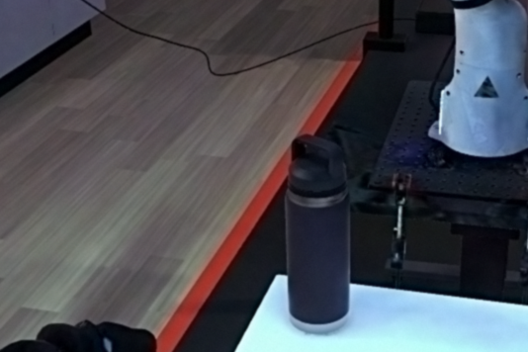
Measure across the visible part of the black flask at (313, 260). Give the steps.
Physical span ≈ 8.5 cm
Edge pixels: (286, 260), (349, 260)
Span in pixels = 349 - 286 = 63 px
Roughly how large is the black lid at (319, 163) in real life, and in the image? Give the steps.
Physical span ≈ 7.2 cm
Edge pixels: (291, 159), (346, 168)
Span in pixels = sqrt((346 - 291)^2 + (168 - 159)^2) = 56 px
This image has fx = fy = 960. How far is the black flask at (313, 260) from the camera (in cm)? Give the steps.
Distance = focal length * physical span / span in pixels = 960 * 8.5 / 63 = 129.5 cm
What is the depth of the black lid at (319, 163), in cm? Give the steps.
Distance = focal length * physical span / span in pixels = 960 * 7.2 / 56 = 123.4 cm
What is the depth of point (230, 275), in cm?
274.7
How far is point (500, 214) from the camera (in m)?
1.420
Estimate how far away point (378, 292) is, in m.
1.412
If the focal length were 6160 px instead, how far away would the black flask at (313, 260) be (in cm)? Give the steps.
Distance = focal length * physical span / span in pixels = 6160 * 8.5 / 63 = 831.1 cm
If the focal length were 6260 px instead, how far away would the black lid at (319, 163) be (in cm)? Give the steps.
Distance = focal length * physical span / span in pixels = 6260 * 7.2 / 56 = 804.9 cm
